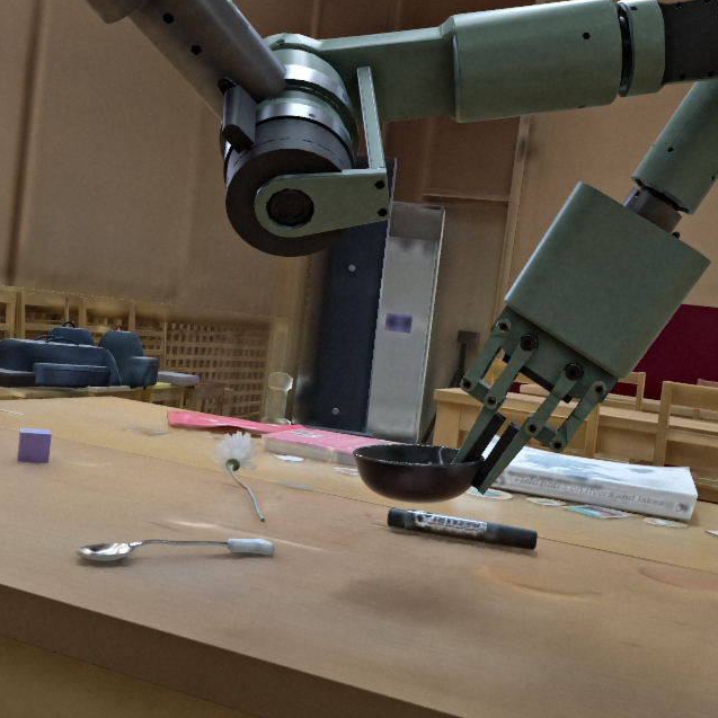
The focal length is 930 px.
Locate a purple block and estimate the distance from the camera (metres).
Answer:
(29, 444), 0.924 metres

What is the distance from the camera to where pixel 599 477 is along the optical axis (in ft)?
3.63

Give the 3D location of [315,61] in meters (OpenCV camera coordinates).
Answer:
(-0.025, -0.167, 0.523)

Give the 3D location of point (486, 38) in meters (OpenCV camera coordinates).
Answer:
(0.073, -0.182, 0.531)

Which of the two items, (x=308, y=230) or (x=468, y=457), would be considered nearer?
(x=308, y=230)

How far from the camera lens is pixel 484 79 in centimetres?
53.4

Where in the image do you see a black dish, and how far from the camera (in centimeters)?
(382, 466), 61.6 centimeters

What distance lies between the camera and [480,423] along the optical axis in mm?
629

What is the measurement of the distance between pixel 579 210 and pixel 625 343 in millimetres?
90

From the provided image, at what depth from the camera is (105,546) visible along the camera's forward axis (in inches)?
24.97

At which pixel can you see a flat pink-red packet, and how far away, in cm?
[221, 424], 133.4 cm

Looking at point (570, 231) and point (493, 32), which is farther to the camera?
point (570, 231)

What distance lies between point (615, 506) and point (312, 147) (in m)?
0.75

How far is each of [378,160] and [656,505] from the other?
73.5cm

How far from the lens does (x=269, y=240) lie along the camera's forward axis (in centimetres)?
48.6

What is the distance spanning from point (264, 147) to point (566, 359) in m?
0.26

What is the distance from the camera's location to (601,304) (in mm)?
600

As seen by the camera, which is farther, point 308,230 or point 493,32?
point 493,32

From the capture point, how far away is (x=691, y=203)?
0.59 m

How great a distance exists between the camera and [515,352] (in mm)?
618
